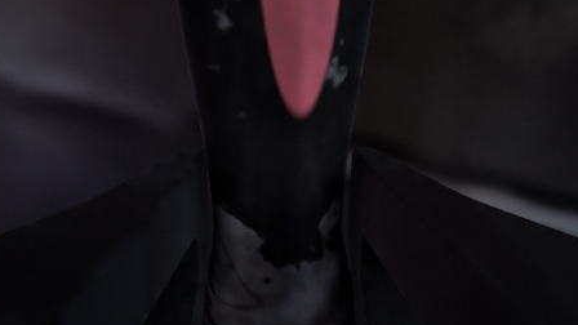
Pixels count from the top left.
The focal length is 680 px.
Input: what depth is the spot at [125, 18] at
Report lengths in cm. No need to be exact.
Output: 14
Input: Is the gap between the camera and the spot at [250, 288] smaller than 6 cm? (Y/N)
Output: N
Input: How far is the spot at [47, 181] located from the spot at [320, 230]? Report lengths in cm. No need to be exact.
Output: 9
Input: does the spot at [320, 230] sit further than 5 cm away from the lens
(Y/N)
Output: Y
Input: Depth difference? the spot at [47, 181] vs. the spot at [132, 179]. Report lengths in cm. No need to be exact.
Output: 8
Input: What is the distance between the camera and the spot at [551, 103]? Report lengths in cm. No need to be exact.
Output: 14
